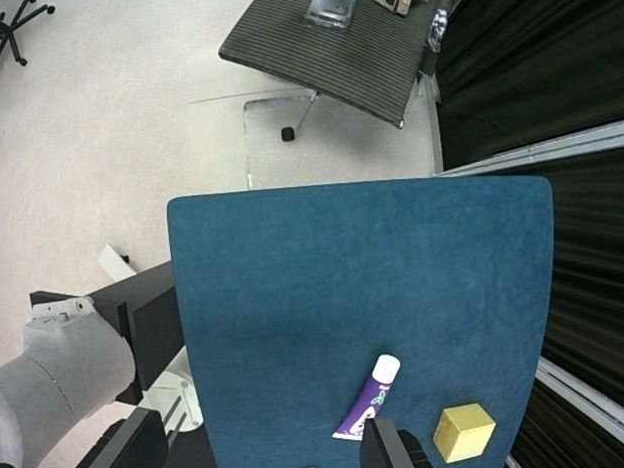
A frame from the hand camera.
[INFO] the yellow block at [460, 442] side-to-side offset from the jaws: 270 mm right
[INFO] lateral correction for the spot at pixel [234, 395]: left
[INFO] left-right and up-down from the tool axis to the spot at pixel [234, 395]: 73 mm left, then 192 mm down
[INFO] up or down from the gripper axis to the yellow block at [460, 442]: down
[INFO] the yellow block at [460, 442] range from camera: 323 mm
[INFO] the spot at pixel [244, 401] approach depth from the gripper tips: 298 mm
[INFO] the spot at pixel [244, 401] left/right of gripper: left
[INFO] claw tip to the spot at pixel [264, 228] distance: 301 mm
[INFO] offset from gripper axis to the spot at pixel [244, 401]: 58 mm left, then 203 mm down
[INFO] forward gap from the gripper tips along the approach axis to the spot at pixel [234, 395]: 298 mm
